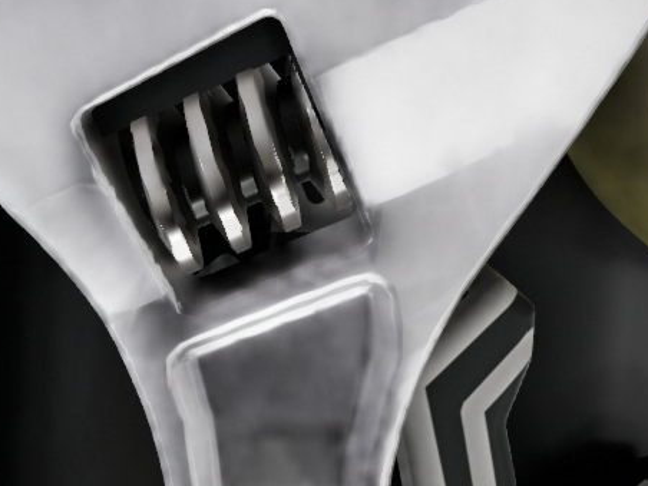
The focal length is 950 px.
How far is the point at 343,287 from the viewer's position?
91 mm

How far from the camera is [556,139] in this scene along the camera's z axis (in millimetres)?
88

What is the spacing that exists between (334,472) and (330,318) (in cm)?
1.7

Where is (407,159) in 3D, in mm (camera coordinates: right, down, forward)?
(7, -7, 86)

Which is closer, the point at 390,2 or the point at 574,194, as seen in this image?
the point at 390,2

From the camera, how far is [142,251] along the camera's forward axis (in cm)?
8.6

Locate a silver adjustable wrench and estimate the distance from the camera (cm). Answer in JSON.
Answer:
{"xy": [250, 360], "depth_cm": 9.4}

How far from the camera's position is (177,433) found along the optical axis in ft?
0.309

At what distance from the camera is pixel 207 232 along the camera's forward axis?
5.83 inches

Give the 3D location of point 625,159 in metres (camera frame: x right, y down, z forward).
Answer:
(0.035, -0.009, 0.111)

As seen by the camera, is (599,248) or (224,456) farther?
(599,248)

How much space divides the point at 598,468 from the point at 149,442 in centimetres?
7.7

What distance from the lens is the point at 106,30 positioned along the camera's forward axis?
7.8 centimetres

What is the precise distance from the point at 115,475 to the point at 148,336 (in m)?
0.079

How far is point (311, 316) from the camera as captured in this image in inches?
3.68

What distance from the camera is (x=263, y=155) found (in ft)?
0.272

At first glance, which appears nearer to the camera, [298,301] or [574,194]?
[298,301]

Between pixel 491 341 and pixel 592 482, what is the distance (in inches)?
1.93
